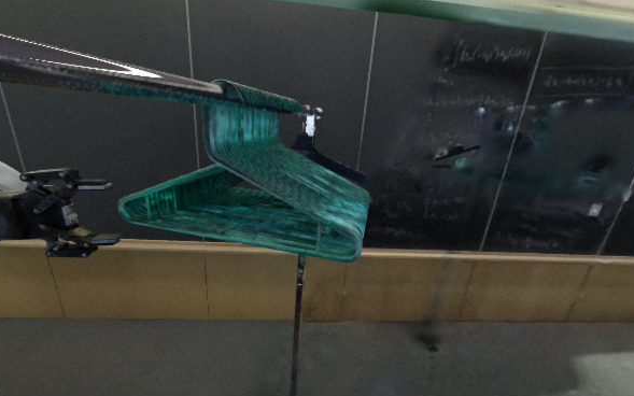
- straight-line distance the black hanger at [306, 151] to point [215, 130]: 1.2 feet
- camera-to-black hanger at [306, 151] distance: 2.3 feet
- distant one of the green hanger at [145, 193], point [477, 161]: Point [477, 161]
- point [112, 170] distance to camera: 5.2 feet
